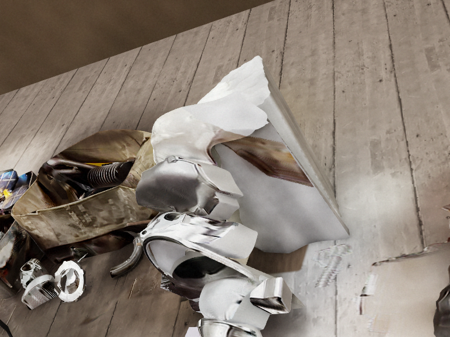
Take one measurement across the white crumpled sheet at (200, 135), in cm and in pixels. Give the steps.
Real size ≈ 23.4 cm
Edge pixels: (153, 150), (267, 116)
Size in pixels = √((267 − 153)² + (150 − 116)²) = 119 px
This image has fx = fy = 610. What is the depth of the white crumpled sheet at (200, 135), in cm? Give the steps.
Distance = focal length × real size / size in pixels = 610 × 23.4 / 119 = 119.9 cm
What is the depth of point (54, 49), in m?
2.79
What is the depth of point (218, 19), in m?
2.56
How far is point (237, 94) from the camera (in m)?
1.15
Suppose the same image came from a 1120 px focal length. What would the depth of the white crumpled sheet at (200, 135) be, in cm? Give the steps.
Distance = focal length × real size / size in pixels = 1120 × 23.4 / 119 = 220.2 cm
